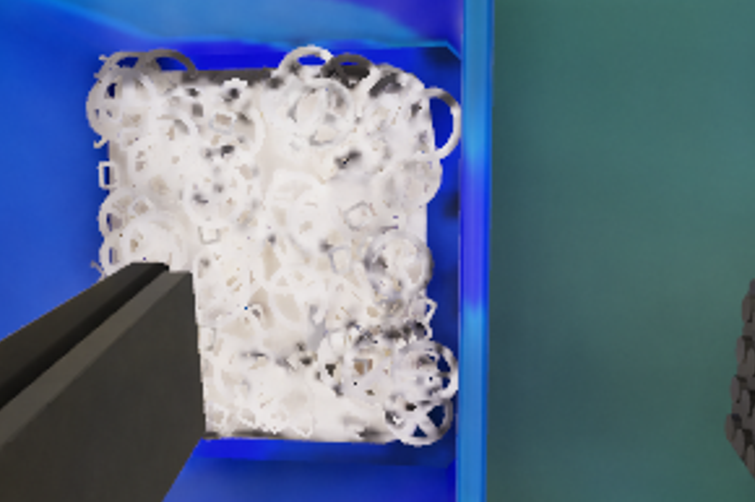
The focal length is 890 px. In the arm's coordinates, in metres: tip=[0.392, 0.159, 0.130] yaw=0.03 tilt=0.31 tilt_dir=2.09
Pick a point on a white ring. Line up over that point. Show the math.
White ring: at (337, 123)
Where the gripper would land: (519, 315)
Error right in the picture ≈ -0.043 m
Error up in the picture ≈ 0.044 m
Picture right, in the arm's axes = (cos(yaw), sin(yaw)) = (cos(0.03), sin(0.03)) = (1.000, 0.030)
Picture up, in the arm's axes = (-sin(yaw), cos(yaw)) = (-0.030, 1.000)
Move = error right × picture right + error up × picture up = -0.043 × (1.000, 0.030) + 0.044 × (-0.030, 1.000) = (-0.044, 0.043) m
Goal = tip + move = (0.392, 0.159) + (-0.044, 0.043) = (0.348, 0.202) m
Length of the move = √((-0.044)² + 0.043²) = 0.062 m
Lined up before moving (within 0.02 m)? 0.062 ≥ 0.02, so no
